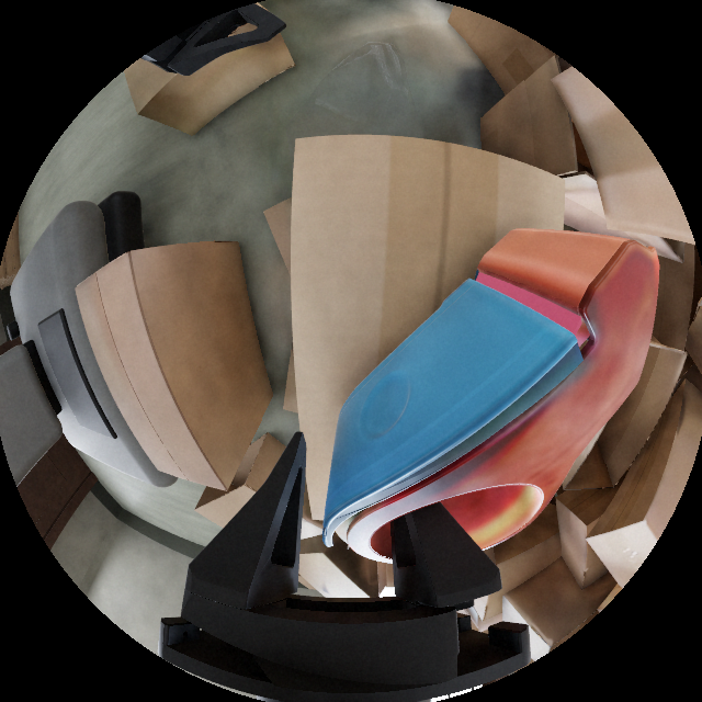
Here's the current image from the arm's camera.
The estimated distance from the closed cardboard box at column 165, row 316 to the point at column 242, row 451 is 19.4cm.
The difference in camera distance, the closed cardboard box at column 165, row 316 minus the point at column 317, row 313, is 5.9cm.
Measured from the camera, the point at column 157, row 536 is 86.8cm away.
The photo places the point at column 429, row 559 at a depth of 4.6cm.
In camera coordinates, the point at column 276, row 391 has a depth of 40.2cm.
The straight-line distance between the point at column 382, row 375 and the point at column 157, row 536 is 179.6cm.
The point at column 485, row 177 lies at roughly 7.9cm from the camera.
